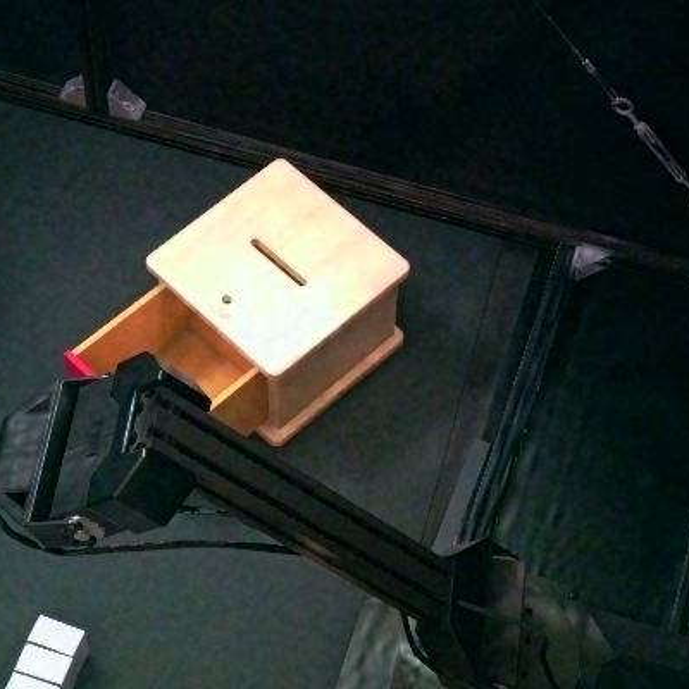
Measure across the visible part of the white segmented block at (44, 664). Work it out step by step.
Real size ≈ 4.6 cm
Edges: (19, 656), (77, 676)
Apparent size = √((77 − 19)² + (676 − 656)²) = 61 px
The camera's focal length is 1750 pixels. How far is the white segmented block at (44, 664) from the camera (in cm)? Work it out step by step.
Distance from the camera = focal length × real size / apparent size = 1750 × 4.6 / 61 = 132.0 cm
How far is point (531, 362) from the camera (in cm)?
143.5
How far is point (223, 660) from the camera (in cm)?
130.1
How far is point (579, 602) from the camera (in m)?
1.299
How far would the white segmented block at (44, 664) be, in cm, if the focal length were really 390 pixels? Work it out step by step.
Distance from the camera = focal length × real size / apparent size = 390 × 4.6 / 61 = 29.4 cm
